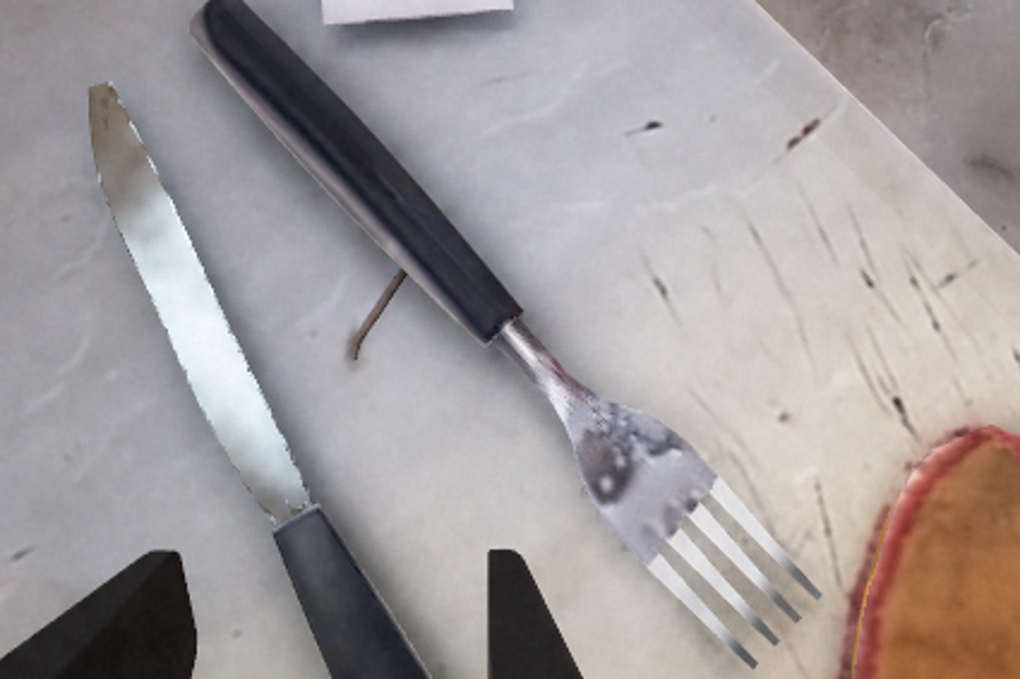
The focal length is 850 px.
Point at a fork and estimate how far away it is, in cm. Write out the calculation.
Position in the image: (661, 481)
Edges: (208, 0), (681, 520)
Size in the image = √((681 - 208)² + (520 - 0)²) = 703 px
True size ≈ 13.3 cm
Distance = focal length · true size / size in the image = 850 · 13.3 / 703 = 16.1 cm
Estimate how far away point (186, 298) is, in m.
0.158
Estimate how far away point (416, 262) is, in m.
0.155
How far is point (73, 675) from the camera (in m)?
0.064
